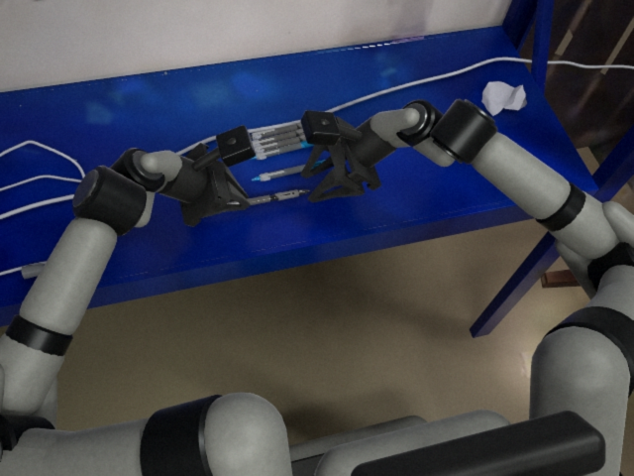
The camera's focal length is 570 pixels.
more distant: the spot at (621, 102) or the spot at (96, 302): the spot at (621, 102)
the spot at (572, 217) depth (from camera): 27.8 inches
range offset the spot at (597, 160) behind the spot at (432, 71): 32.5 inches
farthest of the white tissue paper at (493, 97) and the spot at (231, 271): the white tissue paper at (493, 97)
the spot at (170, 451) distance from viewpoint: 18.4 inches
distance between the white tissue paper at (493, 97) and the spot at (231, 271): 21.4 inches
